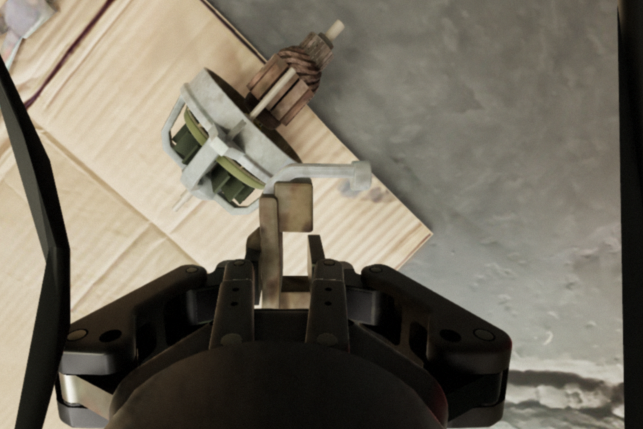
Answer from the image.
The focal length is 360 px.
What lateral and vertical jog brings the TCP onto the line toward the teal handled pliers near [33, 2]? 207 mm left and 162 mm up in the gripper frame.
Figure out the three-component gripper-frame offset to the rotor near [248, 138]. That's 23 mm left, 60 mm up and 31 mm forward.
Would the teal handled pliers near [33, 2] remain out ahead of the end effector after it moves 180 mm forward? Return a boolean. False
